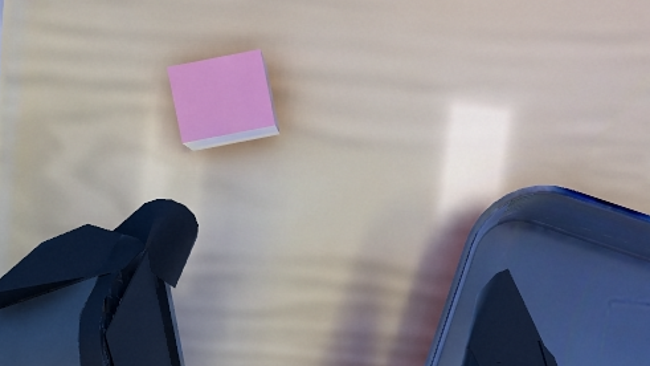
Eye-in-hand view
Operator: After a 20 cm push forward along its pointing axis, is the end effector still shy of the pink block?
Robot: No.
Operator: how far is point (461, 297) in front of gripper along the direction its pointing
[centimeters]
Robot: 6.9 cm.
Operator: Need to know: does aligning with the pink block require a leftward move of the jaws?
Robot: Yes.
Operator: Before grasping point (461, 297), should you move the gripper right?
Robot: Yes.
